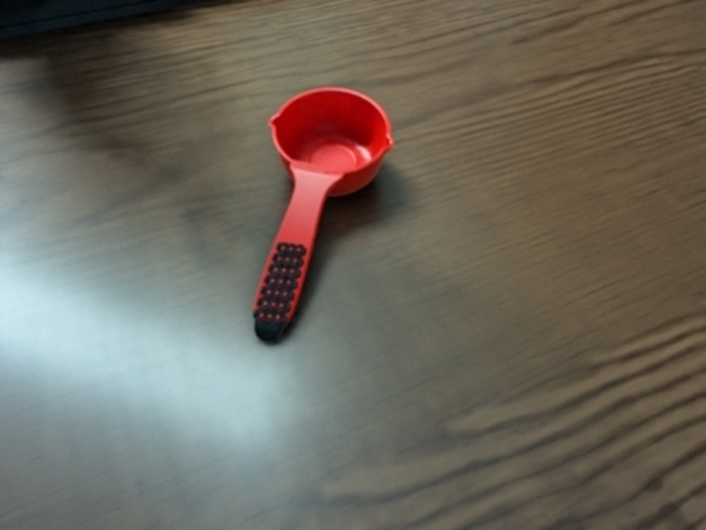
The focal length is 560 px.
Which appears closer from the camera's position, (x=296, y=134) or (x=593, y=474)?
(x=593, y=474)

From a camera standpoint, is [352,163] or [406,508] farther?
[352,163]

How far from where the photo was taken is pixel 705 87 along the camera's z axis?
1.371 ft

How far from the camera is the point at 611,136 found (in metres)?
0.375

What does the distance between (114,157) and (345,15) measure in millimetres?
228

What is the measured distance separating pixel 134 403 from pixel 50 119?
21.4cm

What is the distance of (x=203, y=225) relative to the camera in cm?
30.8

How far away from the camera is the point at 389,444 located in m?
0.237

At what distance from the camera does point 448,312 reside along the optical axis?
0.280 metres

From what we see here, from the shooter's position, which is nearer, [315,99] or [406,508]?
[406,508]

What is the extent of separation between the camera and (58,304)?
27.1cm

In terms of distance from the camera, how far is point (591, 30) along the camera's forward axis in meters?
0.462

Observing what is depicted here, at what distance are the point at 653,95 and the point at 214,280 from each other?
1.115 ft

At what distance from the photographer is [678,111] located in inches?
15.63

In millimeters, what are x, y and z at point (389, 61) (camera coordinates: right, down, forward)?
(27, -152, 418)

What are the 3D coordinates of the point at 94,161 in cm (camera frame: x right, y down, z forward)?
(-15.4, -6.2, 33.5)

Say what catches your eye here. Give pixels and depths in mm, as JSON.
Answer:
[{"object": "red scoop", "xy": [357, 137], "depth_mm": 346}]

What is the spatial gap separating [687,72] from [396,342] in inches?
13.34
